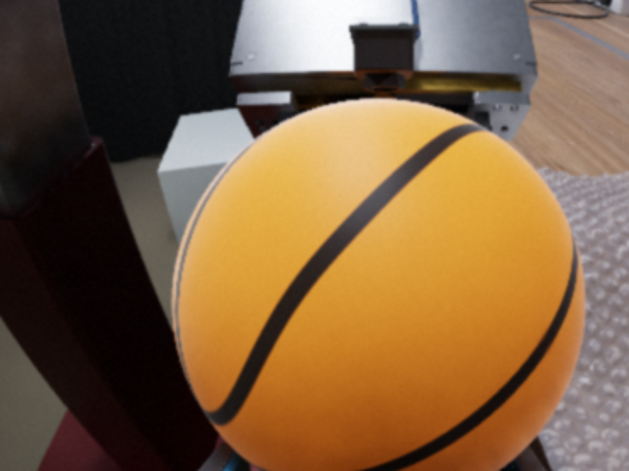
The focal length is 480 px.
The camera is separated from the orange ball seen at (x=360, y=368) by 8.4 centimetres.
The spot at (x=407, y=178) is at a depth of 9.2 centimetres.
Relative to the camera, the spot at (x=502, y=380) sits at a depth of 8.6 centimetres.
